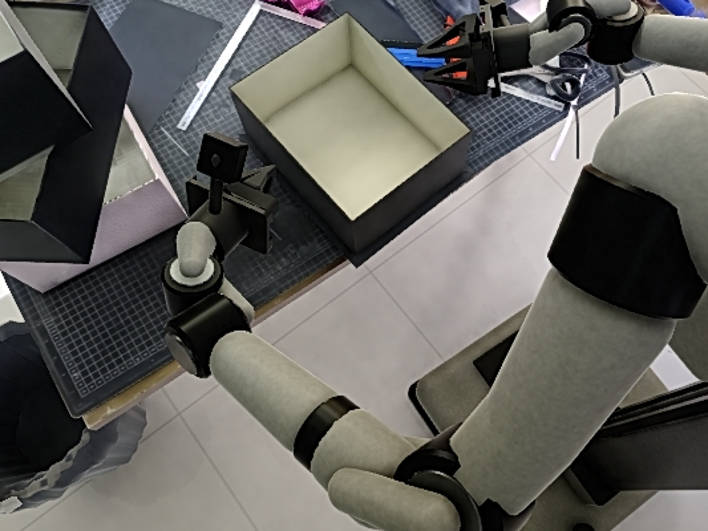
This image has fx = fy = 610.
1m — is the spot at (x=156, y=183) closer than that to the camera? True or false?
true

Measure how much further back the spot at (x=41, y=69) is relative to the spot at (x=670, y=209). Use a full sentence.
The range offset of the spot at (x=41, y=69) beyond the spot at (x=670, y=209) is 0.242m.

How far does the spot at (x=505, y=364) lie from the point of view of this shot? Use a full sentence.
Seen from the camera, the spot at (x=505, y=364) lies at a depth of 0.380m.

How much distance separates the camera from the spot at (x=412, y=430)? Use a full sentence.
Relative to the camera, the spot at (x=412, y=430) sits at a depth of 1.457m.

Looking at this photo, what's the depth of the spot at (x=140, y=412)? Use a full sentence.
The estimated depth of the spot at (x=140, y=412) from the camera is 1.450m.

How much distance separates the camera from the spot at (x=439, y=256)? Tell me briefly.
The scene depth at the spot at (x=439, y=256) is 1.607m.

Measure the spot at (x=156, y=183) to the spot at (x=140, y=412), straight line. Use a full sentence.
The vector from the spot at (x=156, y=183) to the spot at (x=140, y=412) has a length of 0.876m.

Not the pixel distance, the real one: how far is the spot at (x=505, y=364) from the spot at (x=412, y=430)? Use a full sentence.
In the real scene, the spot at (x=505, y=364) and the spot at (x=412, y=430) are separated by 1.128m, point to point.

